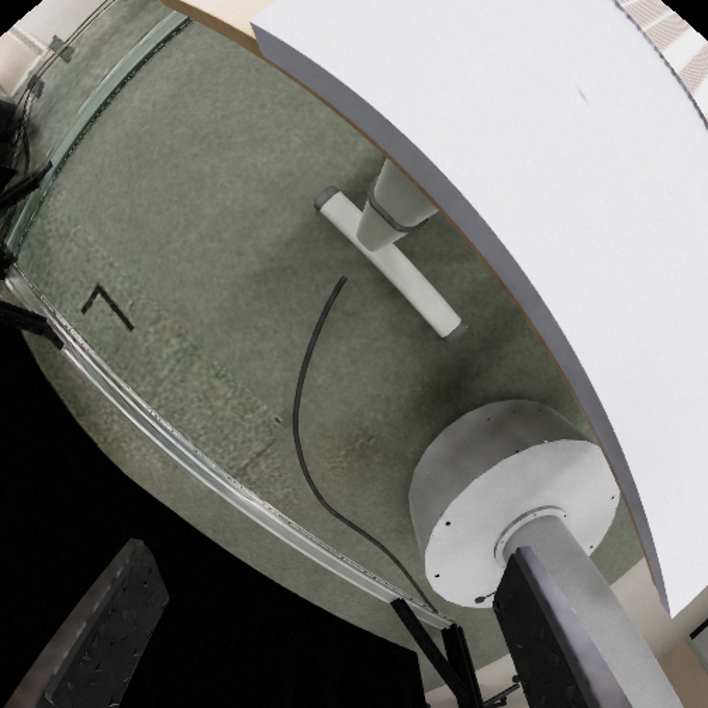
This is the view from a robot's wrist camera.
Closer to the jaws, the point at (665,211) or is it the point at (607,189)?
The point at (607,189).

Shift the hand to face the point at (572,293): how much over and up or down?
Right: 75 mm; up: 76 mm.

From where this photo was taken, how far away is the point at (572,293)?
89 mm.

